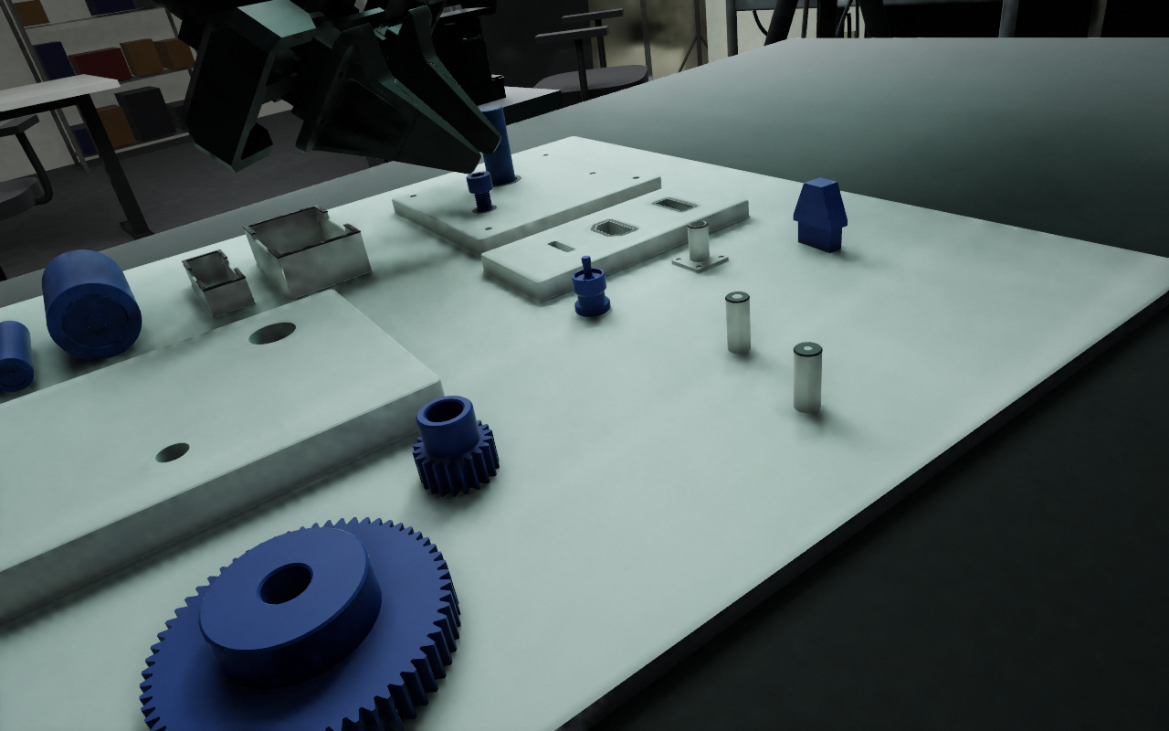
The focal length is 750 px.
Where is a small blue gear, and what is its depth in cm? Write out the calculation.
Position in the image: (458, 450)
Opposite edges: (438, 397), (467, 494)
Span in the image = √((467 - 438)² + (494 - 397)²) = 101 px
Physical span ≈ 2.7 cm
Depth = focal length · physical span / span in the image = 750 · 2.7 / 101 = 20.0 cm
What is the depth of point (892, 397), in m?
0.213
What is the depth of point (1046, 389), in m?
0.214
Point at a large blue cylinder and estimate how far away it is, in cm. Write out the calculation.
Position in the image: (100, 295)
Opposite edges: (46, 324), (129, 286)
Span in the image = √((129 - 46)² + (324 - 286)²) = 91 px
Physical span ≈ 3.5 cm
Depth = focal length · physical span / span in the image = 750 · 3.5 / 91 = 28.8 cm
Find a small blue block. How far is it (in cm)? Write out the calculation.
Position in the image: (820, 215)
Opposite edges: (812, 247), (830, 180)
Span in the image = √((830 - 812)² + (247 - 180)²) = 69 px
Physical span ≈ 2.8 cm
Depth = focal length · physical span / span in the image = 750 · 2.8 / 69 = 30.4 cm
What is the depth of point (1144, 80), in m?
0.488
